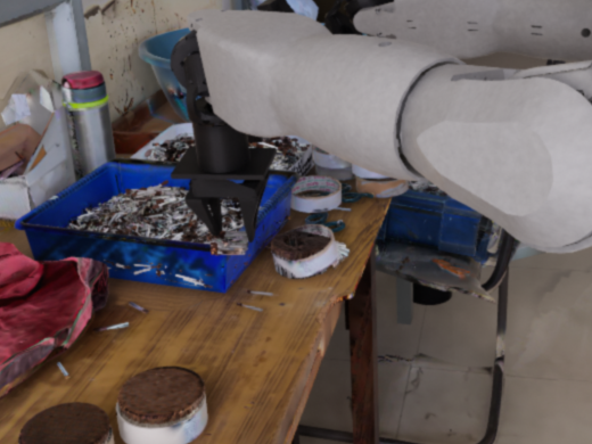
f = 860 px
1. I want to know how far the filled ring at column 181, row 417 is from the point at column 161, row 171.
Best guess: 582 mm.
2. Range to the filled ring at column 181, row 417?
Around 798 mm.
3. Estimate depth: the red cloth at column 22, row 333.
It's roughly 935 mm from the lens.
4. Which one is less deep in the scene, the point at column 161, row 171 or the point at column 130, row 396?
The point at column 130, row 396 is in front.
5. How much distance separates the camera from the steel flask at column 97, row 136?
Roughly 1315 mm.
6. Please identify which of the point at column 40, row 159 and the point at column 315, row 63 is nearest the camera.
The closer one is the point at column 315, row 63.
